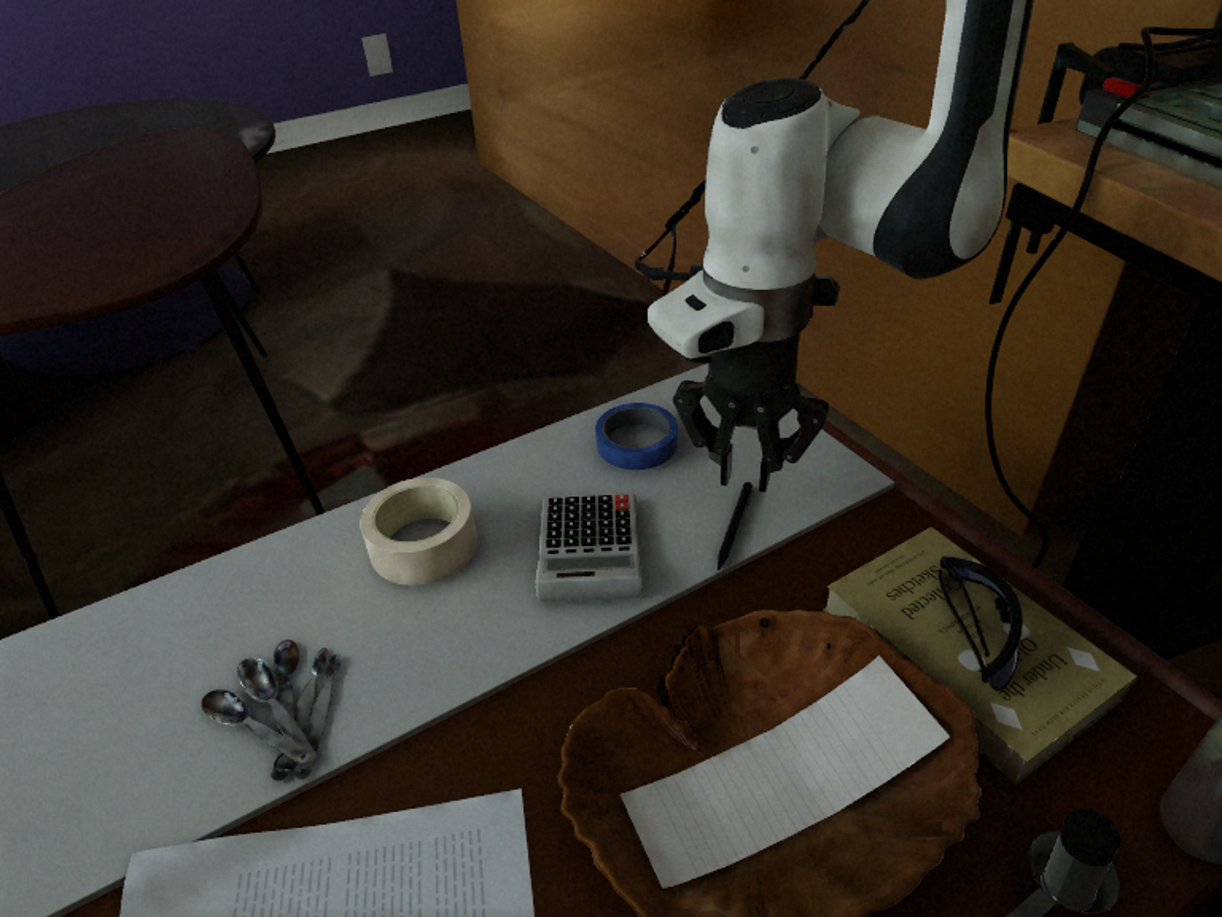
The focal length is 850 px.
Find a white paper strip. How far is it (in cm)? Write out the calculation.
Position in the image: (828, 771)
Opposite edges: (644, 848), (919, 701)
Apparent size = √((919 − 644)² + (848 − 701)²) = 312 px
True size ≈ 23.5 cm
Depth = focal length × true size ÷ apparent size = 850 × 23.5 ÷ 312 = 64.0 cm
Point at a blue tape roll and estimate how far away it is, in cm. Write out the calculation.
Position in the image: (605, 427)
Opposite edges: (595, 436), (677, 436)
Apparent size = 677 − 595 = 82 px
True size ≈ 9.0 cm
Depth = focal length × true size ÷ apparent size = 850 × 9.0 ÷ 82 = 93.3 cm
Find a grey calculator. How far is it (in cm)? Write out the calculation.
Position in the image: (583, 558)
Opposite edges: (539, 549), (639, 545)
Apparent size = √((639 − 539)² + (549 − 545)²) = 100 px
True size ≈ 9.6 cm
Depth = focal length × true size ÷ apparent size = 850 × 9.6 ÷ 100 = 81.6 cm
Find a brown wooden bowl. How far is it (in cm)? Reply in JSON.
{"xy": [735, 666], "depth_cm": 70.2}
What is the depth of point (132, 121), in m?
2.016
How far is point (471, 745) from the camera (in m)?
0.680
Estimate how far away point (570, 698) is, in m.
0.711
